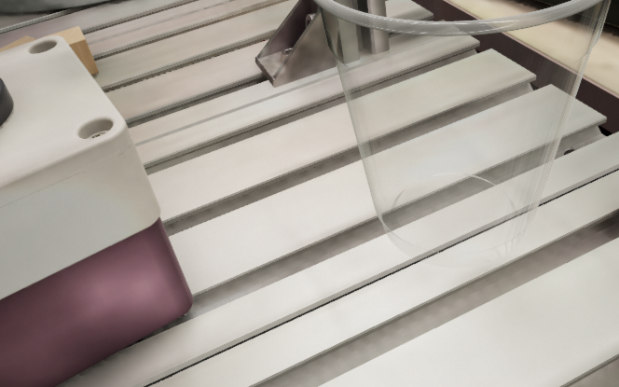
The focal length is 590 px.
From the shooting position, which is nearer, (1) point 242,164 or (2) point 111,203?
(2) point 111,203

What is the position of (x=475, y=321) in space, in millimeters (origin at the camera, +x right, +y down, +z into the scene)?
(47, 36, 167)

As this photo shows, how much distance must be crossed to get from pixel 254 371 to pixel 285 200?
71mm

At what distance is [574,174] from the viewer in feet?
0.68

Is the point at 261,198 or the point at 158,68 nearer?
the point at 261,198

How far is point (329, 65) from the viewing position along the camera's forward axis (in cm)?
28.4

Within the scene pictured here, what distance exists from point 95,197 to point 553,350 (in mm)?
124

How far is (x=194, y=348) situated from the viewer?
0.17 metres

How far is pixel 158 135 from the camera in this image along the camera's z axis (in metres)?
0.26

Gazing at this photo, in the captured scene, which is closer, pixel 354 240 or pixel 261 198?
pixel 354 240

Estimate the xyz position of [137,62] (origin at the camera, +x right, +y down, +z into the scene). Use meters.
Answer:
(-0.092, -0.070, 0.318)

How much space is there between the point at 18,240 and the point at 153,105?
15.2cm

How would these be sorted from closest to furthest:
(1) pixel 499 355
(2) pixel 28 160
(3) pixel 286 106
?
(2) pixel 28 160 < (1) pixel 499 355 < (3) pixel 286 106

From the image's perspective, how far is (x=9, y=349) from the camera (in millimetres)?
154

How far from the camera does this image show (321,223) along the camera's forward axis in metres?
0.20

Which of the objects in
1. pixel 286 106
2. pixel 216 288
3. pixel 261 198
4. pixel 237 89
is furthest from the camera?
pixel 237 89

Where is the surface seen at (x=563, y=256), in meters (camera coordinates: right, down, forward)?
(0.083, 0.021, 0.191)

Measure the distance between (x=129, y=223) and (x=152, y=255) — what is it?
1.5cm

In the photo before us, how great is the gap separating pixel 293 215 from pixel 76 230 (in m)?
0.08

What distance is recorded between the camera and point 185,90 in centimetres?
28.8

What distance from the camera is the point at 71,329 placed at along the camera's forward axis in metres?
0.16

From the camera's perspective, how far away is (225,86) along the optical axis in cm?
28.7

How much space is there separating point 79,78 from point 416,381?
122 millimetres
